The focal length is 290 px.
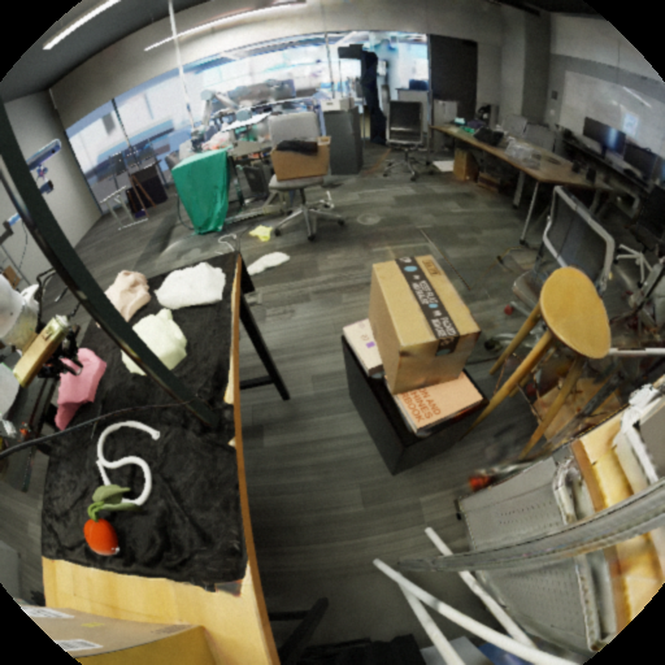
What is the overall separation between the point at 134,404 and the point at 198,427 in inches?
8.16

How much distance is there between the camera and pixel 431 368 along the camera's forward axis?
75.4 cm

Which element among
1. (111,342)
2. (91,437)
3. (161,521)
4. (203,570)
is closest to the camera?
(203,570)

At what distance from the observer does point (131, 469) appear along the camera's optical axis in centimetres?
43.8

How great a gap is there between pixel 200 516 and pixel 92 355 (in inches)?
21.95

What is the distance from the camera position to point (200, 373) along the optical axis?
577 mm

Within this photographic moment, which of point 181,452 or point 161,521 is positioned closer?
point 161,521

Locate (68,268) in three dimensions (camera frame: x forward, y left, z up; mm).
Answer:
(190, 257, 62)

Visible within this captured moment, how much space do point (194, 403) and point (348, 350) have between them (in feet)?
2.21

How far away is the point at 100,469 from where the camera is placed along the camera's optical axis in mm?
424

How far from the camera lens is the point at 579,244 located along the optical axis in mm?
779

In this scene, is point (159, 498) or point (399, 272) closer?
point (159, 498)

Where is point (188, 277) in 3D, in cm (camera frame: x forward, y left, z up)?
(71.2, 39.5, 15.2)

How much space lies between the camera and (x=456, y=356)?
731mm

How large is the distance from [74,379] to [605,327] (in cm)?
158.0

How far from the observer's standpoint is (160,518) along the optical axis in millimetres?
372

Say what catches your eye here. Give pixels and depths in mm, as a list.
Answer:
- metal rail (544,547): 238 mm
- closed cardboard box (443,331): 664 mm
- stool (563,291): 762 mm
- white tube (417,608): 555 mm
- mesh chair (579,231): 764 mm

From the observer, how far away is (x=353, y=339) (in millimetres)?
991
